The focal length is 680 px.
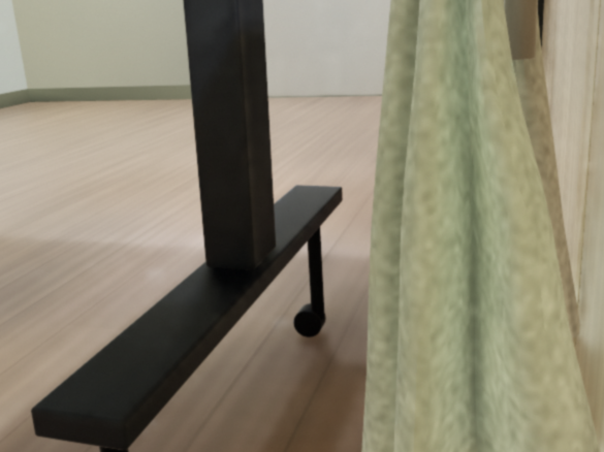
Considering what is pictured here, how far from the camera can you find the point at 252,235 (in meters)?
0.747

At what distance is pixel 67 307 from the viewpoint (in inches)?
51.77

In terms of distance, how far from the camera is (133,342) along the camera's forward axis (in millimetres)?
606

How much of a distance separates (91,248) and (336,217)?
0.610m

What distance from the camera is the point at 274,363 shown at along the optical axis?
1060mm

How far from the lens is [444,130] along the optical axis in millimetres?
219

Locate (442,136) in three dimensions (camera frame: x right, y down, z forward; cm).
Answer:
(4.5, -2.9, 21.8)

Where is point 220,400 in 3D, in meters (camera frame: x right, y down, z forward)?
(-0.115, 0.247, 0.968)

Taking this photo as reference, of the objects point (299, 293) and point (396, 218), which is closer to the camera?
point (396, 218)

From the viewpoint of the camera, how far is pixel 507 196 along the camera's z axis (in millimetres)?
207

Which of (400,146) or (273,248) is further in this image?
(273,248)

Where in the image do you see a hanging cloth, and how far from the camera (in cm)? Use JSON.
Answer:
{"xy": [486, 313], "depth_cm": 23.2}

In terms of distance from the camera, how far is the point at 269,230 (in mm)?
800

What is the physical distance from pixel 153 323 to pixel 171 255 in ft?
3.061

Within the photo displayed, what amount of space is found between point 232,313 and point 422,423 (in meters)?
0.463

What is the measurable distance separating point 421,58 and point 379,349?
11.6cm

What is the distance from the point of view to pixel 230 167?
0.726 meters

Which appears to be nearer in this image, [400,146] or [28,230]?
[400,146]
